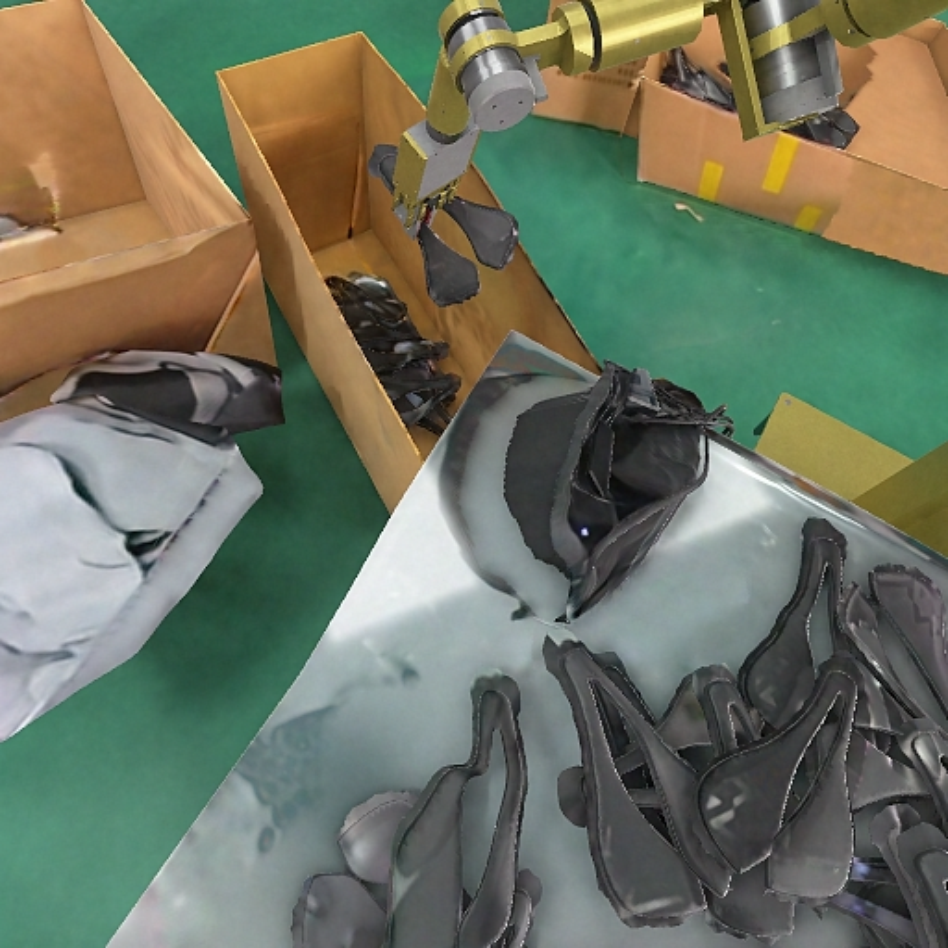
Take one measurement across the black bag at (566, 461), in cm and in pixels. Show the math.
Physical size ≈ 20.1 cm
Endpoints: (516, 423), (660, 533)
Size in pixels = √((660 - 516)² + (533 - 423)²) = 181 px
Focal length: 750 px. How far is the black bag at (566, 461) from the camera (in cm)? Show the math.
Depth = focal length · physical size / size in pixels = 750 · 20.1 / 181 = 83.3 cm
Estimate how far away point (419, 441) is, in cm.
169.1
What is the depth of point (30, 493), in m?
1.104
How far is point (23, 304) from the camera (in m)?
1.212
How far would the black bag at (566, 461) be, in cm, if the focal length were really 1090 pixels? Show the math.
Depth = focal length · physical size / size in pixels = 1090 · 20.1 / 181 = 121.0 cm
